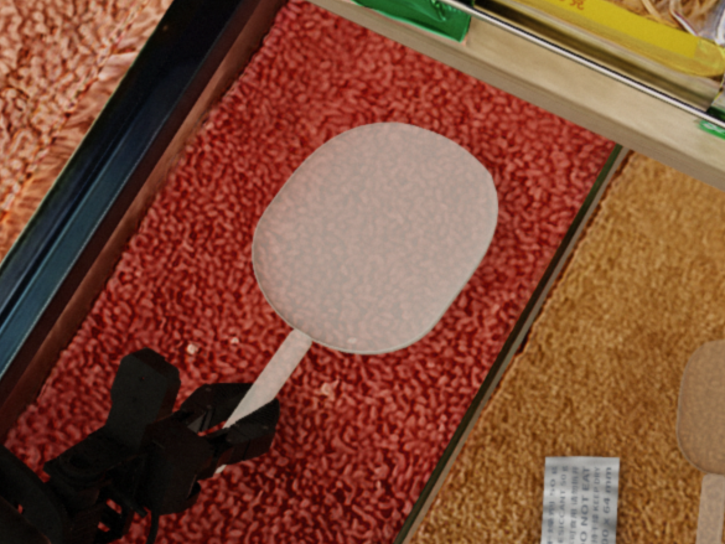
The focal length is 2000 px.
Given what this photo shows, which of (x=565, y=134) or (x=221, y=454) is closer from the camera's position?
(x=221, y=454)

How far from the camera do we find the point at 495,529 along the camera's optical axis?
1775 mm

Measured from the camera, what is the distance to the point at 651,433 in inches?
71.59

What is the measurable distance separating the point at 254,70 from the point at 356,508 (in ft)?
1.502

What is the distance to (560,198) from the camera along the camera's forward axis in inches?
74.48

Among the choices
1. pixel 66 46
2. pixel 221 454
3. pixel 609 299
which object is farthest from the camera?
pixel 66 46

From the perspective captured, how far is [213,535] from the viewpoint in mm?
1817

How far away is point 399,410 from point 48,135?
18.29 inches

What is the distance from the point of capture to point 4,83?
2.048 metres

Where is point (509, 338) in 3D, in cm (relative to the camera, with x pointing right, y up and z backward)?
(13.3, -6.0, -179.8)

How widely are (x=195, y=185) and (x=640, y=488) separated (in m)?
0.517

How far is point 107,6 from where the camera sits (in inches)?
81.74

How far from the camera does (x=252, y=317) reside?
6.281 ft

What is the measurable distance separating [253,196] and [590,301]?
1.147 ft

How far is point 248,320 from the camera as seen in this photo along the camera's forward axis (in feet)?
6.275

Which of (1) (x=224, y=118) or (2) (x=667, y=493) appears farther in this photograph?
(1) (x=224, y=118)

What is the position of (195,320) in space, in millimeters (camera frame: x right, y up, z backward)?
(-161, -46, -1922)
